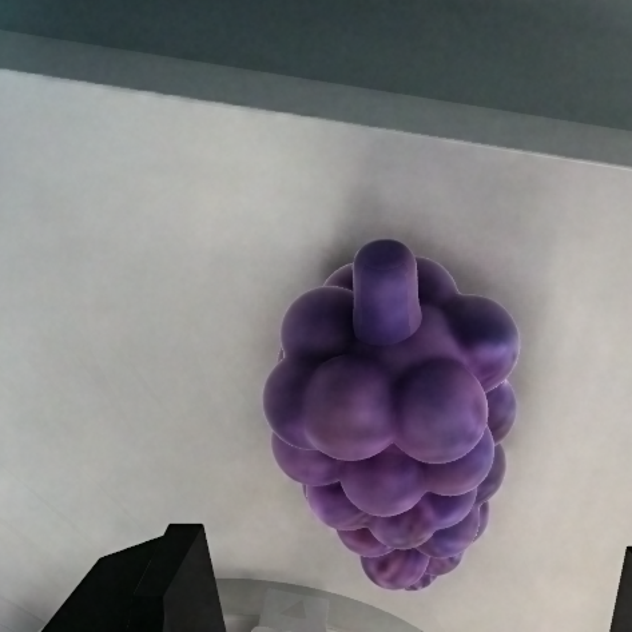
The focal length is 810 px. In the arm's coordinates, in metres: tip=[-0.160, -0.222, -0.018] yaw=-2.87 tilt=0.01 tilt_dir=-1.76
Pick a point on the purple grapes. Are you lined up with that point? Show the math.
Purple grapes: pixel (400, 368)
Going straight down, the gripper lands at: (422, 456)
Gap right in the image ~ -0.003 m
Gap up in the image ~ 0.014 m
Image right, in the arm's axes = (cos(yaw), sin(yaw)) = (cos(-2.87), sin(-2.87)) = (-0.963, -0.268)
Image up, in the arm's axes = (-sin(yaw), cos(yaw)) = (0.268, -0.963)
Move = gap right * image right + gap up * image up = -0.003 * (-0.963, -0.268) + 0.014 * (0.268, -0.963) = (0.007, -0.013) m
Goal = tip + move = (-0.160, -0.222) + (0.007, -0.013) = (-0.153, -0.235) m
Distance to move = sqrt(0.007**2 + (-0.013)**2) = 0.015 m
Lined up (within 0.02 m)? 0.015 < 0.02, so yes
